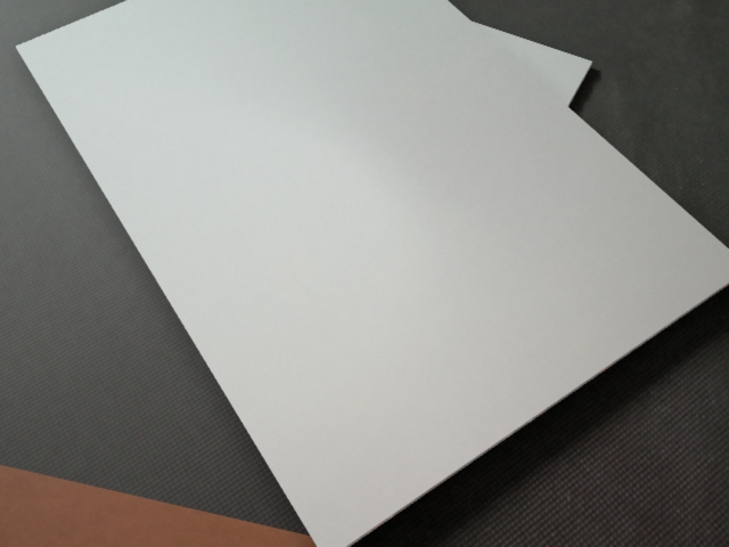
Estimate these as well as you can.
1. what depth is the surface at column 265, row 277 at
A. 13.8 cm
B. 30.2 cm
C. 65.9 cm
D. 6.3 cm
B
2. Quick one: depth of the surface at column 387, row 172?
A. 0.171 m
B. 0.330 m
B
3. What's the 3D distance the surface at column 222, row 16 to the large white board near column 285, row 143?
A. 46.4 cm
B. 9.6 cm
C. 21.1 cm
B
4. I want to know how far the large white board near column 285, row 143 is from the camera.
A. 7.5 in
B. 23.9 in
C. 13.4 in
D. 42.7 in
C
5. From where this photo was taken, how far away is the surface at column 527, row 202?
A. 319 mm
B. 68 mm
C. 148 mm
A
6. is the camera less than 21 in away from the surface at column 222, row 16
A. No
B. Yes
B
